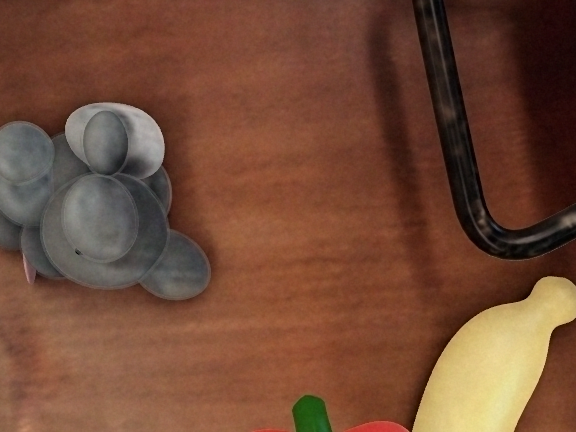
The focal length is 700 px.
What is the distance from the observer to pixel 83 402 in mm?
221

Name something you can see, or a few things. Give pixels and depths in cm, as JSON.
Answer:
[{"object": "grey plush mouse", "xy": [60, 182], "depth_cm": 19.3}, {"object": "yellow toy banana", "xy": [481, 366], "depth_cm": 19.5}]

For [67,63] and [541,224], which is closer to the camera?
[541,224]

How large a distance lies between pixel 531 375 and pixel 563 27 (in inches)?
4.31

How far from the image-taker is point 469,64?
21.9cm

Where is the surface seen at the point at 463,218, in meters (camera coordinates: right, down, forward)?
(0.046, 0.001, 0.179)

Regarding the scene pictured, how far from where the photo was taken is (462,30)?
0.22m

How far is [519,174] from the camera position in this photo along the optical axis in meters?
0.22

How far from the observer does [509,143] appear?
0.719 ft

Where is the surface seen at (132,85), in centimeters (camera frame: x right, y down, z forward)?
(-4.9, -4.1, 21.9)

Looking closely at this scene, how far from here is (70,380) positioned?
8.68 inches

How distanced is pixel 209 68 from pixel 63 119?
4.8 centimetres

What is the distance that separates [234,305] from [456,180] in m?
0.08

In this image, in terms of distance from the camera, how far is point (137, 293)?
0.22 m

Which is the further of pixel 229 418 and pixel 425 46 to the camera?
pixel 229 418

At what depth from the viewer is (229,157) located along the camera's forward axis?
219 millimetres

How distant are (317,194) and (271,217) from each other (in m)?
0.02
